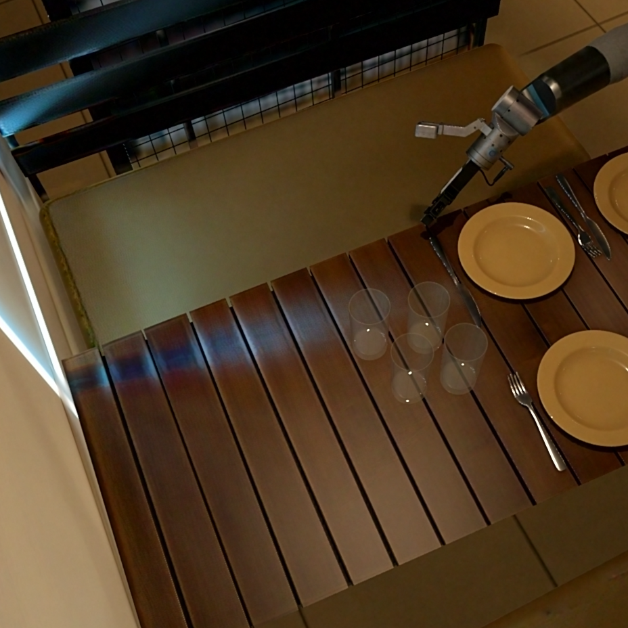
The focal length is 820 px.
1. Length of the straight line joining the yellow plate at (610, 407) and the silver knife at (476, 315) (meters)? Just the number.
0.30
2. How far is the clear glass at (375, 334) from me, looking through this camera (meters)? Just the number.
1.45
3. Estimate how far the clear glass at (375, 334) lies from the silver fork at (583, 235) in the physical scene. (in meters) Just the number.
0.51
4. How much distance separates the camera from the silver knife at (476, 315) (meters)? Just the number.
1.57
